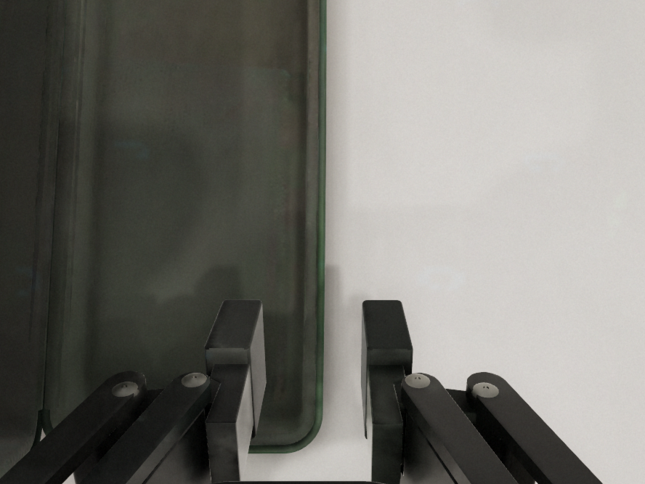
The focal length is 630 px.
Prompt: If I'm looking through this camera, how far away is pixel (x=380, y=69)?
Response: 17.4 cm.

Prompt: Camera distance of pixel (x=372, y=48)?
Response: 17.5 cm.

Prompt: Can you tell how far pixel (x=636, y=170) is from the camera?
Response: 16.9 cm.

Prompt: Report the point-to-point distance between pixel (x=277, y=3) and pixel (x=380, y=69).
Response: 3.4 cm.

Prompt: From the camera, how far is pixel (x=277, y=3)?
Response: 17.5 cm.

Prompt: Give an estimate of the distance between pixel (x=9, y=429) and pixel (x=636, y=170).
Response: 16.9 cm.

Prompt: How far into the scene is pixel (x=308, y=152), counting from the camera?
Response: 15.6 cm.

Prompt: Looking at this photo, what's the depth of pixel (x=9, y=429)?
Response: 14.3 cm.

